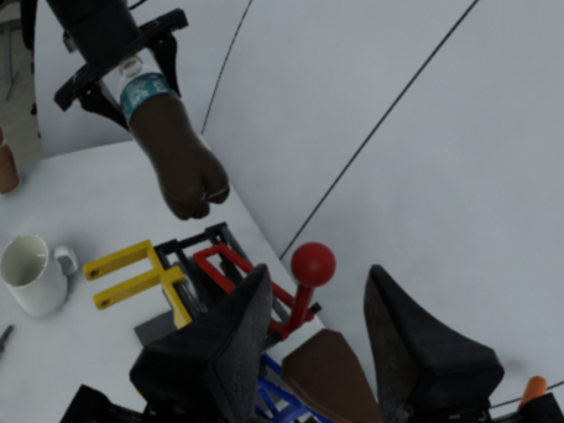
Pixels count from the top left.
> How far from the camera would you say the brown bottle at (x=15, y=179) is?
Roughly 36 centimetres
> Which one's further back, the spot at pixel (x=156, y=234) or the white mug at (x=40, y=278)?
The spot at pixel (x=156, y=234)
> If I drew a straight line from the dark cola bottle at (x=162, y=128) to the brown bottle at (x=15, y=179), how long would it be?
Roughly 44 centimetres
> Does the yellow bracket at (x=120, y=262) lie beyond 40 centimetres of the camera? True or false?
False
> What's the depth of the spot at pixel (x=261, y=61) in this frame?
Roughly 47 centimetres
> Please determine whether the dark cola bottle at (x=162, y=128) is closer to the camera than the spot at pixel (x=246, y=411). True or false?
False
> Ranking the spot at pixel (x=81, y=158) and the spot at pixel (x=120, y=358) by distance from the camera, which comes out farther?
The spot at pixel (x=81, y=158)
